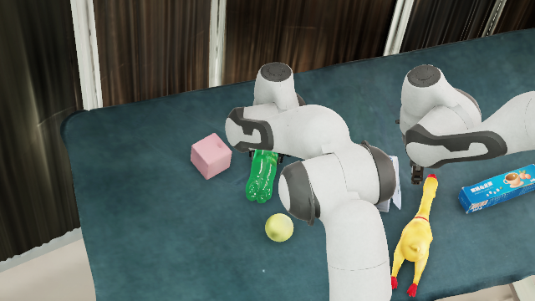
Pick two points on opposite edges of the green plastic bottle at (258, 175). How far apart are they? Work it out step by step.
True span: about 5.9 cm
Opposite edges: (250, 174), (274, 178)
Span in pixels = sqrt((274 - 250)^2 + (178 - 174)^2) = 24 px
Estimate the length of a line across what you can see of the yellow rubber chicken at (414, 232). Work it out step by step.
True span: about 7.1 cm
Opposite edges: (403, 228), (432, 238)
Span in pixels = sqrt((432 - 403)^2 + (238 - 228)^2) = 31 px
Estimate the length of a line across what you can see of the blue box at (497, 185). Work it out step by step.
True span: about 6.6 cm
Opposite edges: (494, 176), (503, 201)
Span in pixels = sqrt((503 - 494)^2 + (201 - 176)^2) = 27 px
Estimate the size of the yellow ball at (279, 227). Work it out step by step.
True span: about 6.6 cm
Opposite edges: (265, 227), (293, 227)
Span in pixels = 293 - 265 = 28 px
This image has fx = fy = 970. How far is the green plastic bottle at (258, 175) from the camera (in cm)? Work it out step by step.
Distance = focal length * true span / span in pixels = 970 * 5.9 / 24 = 238.5 cm
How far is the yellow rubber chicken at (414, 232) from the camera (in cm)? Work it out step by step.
Distance = focal length * true span / span in pixels = 970 * 7.1 / 31 = 222.2 cm
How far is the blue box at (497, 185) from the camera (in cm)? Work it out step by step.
Distance = focal length * true span / span in pixels = 970 * 6.6 / 27 = 237.1 cm
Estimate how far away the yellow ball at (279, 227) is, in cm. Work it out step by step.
Distance = focal length * true span / span in pixels = 970 * 6.6 / 28 = 228.6 cm
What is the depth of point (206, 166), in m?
2.335
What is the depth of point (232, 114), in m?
2.103
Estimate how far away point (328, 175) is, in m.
1.729
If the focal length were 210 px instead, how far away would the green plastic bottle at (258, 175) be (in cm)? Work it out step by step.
Distance = focal length * true span / span in pixels = 210 * 5.9 / 24 = 51.6 cm
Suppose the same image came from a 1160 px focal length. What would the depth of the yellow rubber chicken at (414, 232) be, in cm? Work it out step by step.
Distance = focal length * true span / span in pixels = 1160 * 7.1 / 31 = 265.7 cm
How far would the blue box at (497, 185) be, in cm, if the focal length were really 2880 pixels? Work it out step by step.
Distance = focal length * true span / span in pixels = 2880 * 6.6 / 27 = 704.0 cm
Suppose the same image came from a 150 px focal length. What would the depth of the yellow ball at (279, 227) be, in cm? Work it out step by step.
Distance = focal length * true span / span in pixels = 150 * 6.6 / 28 = 35.4 cm
